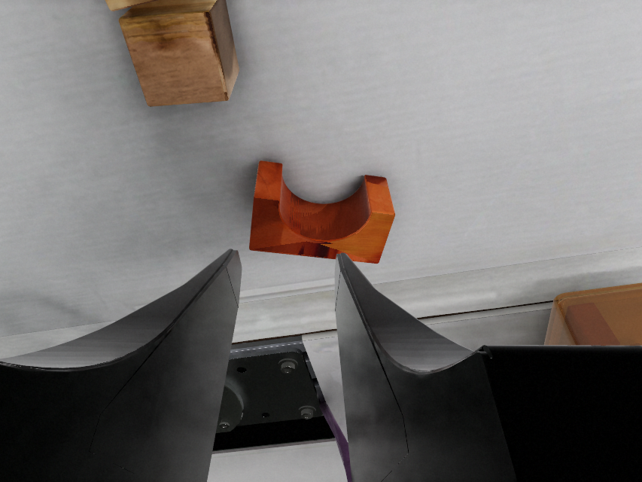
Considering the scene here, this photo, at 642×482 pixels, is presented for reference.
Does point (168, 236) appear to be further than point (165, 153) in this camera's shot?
Yes

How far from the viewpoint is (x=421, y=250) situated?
0.800 ft

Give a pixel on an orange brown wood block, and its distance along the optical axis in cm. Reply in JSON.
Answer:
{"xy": [278, 231], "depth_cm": 19.5}

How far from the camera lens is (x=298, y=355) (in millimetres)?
282

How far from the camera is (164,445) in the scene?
0.084m

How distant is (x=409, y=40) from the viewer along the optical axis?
174mm

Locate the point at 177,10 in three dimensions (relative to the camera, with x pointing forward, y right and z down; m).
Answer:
(0.143, -0.045, -0.072)

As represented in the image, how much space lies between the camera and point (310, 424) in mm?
373

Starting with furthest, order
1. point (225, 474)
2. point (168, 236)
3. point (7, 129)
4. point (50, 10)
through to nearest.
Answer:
point (225, 474) → point (168, 236) → point (7, 129) → point (50, 10)

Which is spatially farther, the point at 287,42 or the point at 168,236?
the point at 168,236

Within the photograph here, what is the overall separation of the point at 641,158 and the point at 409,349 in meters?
0.198

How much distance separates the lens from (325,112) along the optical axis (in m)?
0.193

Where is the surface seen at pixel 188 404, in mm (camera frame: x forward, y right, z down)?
(98, -28, 35)

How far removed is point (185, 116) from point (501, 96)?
0.133 meters

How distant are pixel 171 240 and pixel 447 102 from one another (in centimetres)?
15.0

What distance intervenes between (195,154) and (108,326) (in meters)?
0.133

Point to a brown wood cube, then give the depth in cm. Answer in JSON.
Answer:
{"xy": [190, 59], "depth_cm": 14.9}

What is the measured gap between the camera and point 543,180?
0.707 ft

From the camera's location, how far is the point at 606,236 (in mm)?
238
